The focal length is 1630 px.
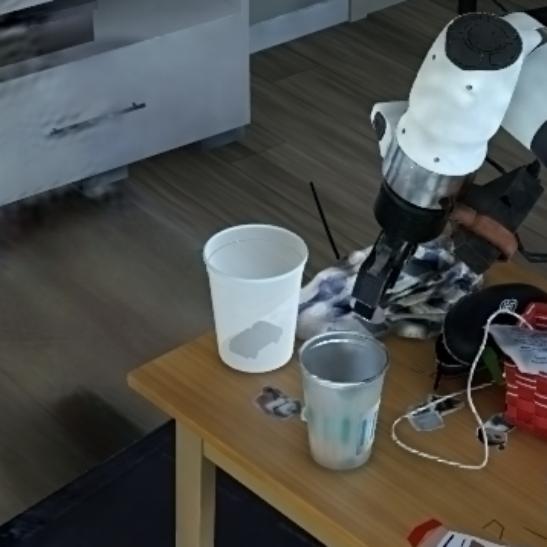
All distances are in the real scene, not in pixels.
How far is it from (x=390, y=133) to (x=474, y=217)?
11.3 cm

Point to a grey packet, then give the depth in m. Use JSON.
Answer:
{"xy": [534, 355], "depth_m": 1.708}

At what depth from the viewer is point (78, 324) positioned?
139.74 inches

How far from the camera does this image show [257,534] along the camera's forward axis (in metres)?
2.40

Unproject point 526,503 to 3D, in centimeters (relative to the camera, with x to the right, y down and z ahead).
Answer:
(25.7, 23.3, 165.2)

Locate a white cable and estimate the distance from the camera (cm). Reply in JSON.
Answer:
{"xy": [491, 364], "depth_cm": 169.2}

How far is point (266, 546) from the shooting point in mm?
2378

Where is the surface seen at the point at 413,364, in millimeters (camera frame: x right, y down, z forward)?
(159, 103, 1852)

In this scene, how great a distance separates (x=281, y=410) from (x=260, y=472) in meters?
0.10

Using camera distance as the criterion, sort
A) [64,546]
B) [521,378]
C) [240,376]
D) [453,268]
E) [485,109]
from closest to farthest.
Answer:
[485,109], [521,378], [240,376], [453,268], [64,546]

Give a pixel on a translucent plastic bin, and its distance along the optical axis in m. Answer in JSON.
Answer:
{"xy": [260, 301], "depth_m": 1.773}

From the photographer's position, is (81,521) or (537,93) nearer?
(537,93)

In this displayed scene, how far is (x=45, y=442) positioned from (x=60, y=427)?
0.179ft

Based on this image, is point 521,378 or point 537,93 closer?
point 537,93

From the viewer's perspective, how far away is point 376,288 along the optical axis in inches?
62.69

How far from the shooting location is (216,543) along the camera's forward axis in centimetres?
238.2

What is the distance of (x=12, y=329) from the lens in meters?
3.54

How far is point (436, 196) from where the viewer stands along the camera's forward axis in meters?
1.53

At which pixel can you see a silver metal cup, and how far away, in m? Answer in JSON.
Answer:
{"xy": [336, 399], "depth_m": 1.634}

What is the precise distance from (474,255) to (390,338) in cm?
38.9

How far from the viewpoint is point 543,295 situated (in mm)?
1838
